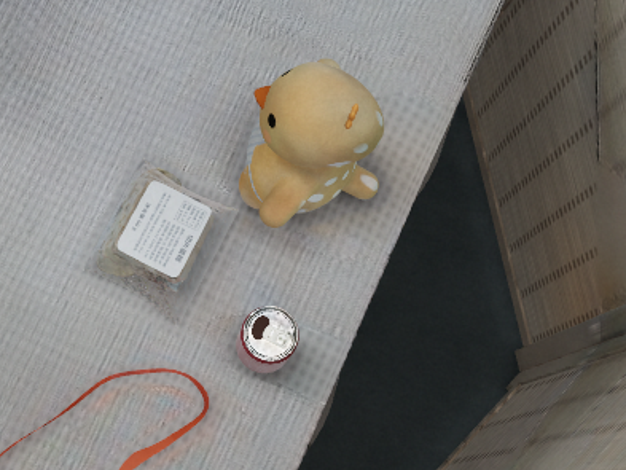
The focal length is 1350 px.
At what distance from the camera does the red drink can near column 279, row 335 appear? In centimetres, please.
From the look of it, the red drink can near column 279, row 335 is 119 centimetres from the camera.
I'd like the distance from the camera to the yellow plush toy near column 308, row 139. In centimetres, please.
Along the camera's viewing axis, the yellow plush toy near column 308, row 139 is 114 centimetres out.
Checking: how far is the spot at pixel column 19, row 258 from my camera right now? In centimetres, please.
The spot at pixel column 19, row 258 has a depth from the camera of 127 centimetres.
